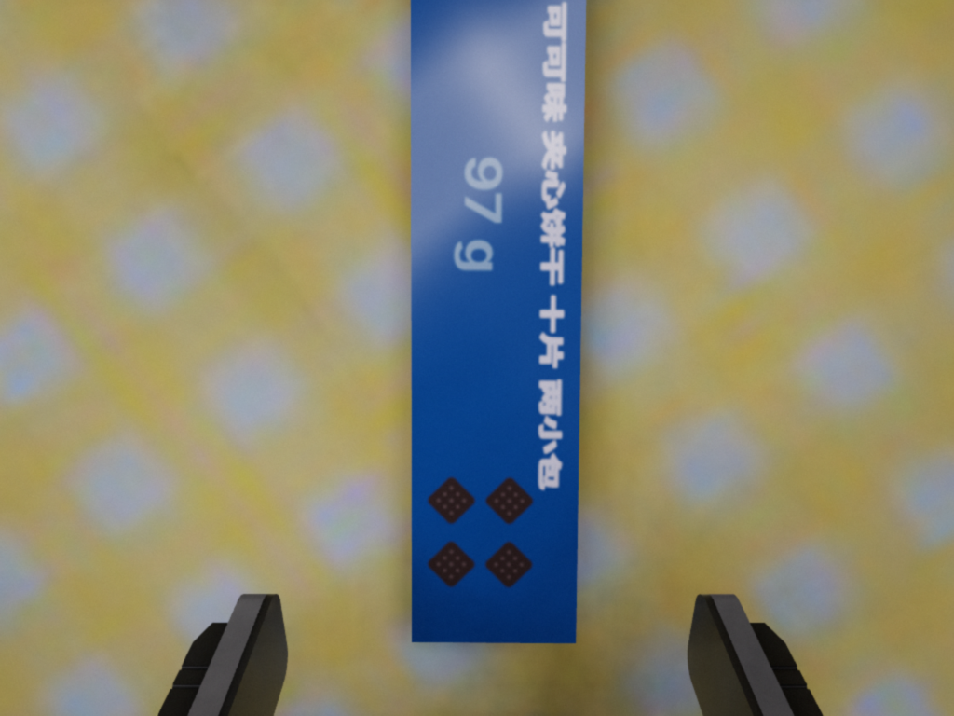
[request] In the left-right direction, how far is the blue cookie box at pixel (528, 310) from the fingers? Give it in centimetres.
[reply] Right by 1.2 cm.
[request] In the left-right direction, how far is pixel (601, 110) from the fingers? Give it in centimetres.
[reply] Right by 3.9 cm.
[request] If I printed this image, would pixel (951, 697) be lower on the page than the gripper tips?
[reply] Yes.
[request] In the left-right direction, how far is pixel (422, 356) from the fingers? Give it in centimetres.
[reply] Left by 1.7 cm.
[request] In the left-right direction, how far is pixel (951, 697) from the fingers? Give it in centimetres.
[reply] Right by 16.5 cm.
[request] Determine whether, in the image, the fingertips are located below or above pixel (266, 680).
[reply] Above.
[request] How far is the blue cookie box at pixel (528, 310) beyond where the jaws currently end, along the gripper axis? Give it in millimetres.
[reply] About 61 mm.
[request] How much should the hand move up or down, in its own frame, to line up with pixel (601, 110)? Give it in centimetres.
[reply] Up by 9.2 cm.
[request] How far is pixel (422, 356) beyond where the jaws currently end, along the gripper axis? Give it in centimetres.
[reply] About 5.7 cm.
